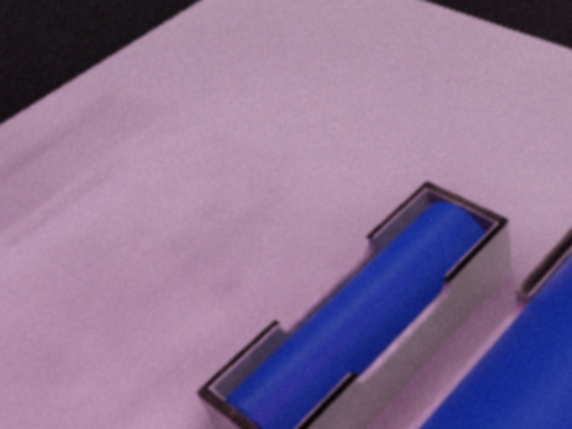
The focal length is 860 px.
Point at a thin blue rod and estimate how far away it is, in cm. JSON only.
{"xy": [351, 318], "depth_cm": 13.1}
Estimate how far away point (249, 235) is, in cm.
16.8
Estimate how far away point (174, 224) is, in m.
0.173
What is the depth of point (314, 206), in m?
0.172
